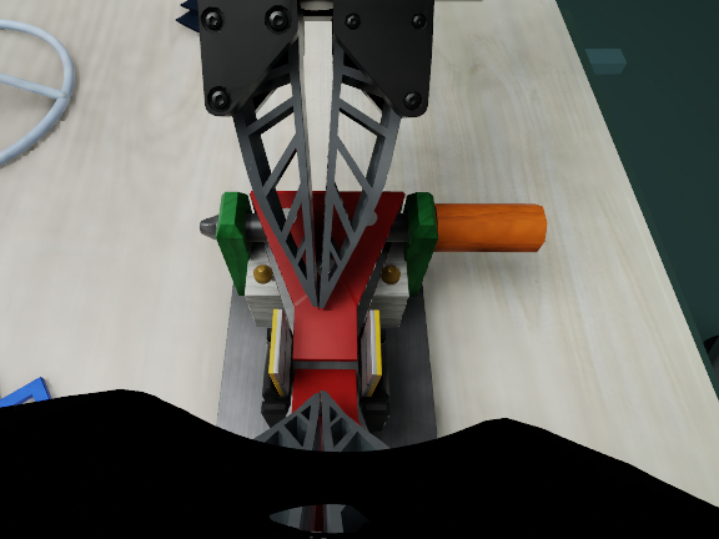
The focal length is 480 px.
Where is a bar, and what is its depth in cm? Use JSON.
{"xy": [478, 218], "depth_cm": 16.8}
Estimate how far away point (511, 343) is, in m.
0.208
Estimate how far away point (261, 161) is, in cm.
13.6
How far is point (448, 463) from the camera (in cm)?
1.7
